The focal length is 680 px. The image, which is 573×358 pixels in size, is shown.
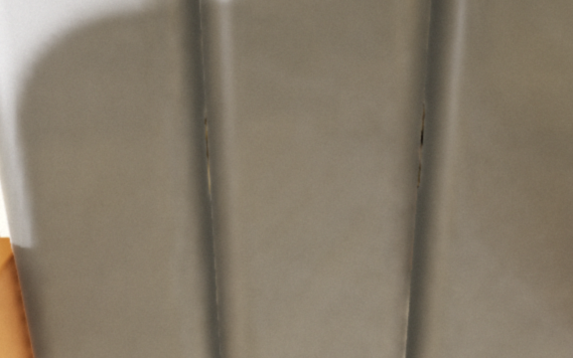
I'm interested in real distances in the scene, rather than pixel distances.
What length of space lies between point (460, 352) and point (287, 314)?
1.6cm

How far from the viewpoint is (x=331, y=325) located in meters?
0.061

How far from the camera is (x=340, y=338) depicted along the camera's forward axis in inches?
2.44

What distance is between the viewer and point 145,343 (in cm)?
6.2

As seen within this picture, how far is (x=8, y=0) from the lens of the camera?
5.1cm

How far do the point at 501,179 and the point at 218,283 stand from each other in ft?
0.085

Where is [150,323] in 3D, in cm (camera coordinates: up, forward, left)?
(-1.3, 6.2, 1.2)

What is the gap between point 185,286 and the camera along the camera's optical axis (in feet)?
0.198

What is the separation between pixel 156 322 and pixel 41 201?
0.015m

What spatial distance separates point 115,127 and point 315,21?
1.8 centimetres

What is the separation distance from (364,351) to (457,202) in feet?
0.054

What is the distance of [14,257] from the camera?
61 mm

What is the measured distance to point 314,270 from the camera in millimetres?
59

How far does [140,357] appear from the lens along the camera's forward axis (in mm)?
63

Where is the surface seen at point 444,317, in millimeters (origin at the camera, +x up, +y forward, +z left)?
(-12, 61, -14)

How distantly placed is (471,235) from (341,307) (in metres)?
0.013

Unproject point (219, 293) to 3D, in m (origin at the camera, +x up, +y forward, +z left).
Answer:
(-0.010, 0.062, 0.006)

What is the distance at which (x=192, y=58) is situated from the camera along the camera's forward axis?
0.054 meters
